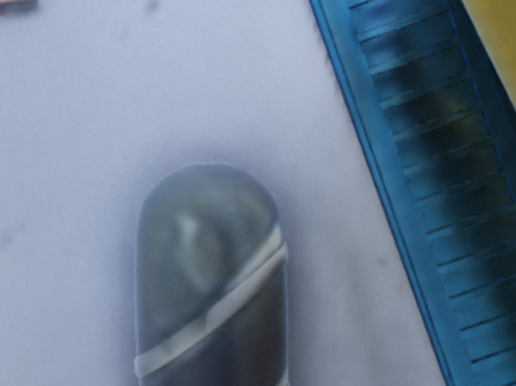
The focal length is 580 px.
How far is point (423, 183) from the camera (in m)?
0.109
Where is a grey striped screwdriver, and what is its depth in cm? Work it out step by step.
Pixel: (203, 225)
Edges: (136, 346), (288, 346)
Size in the image = 288 − 136 = 152 px
True size ≈ 2.4 cm
Depth = focal length × true size / size in the image = 580 × 2.4 / 152 = 9.2 cm
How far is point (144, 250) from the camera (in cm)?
9.2
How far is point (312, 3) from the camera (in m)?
0.107
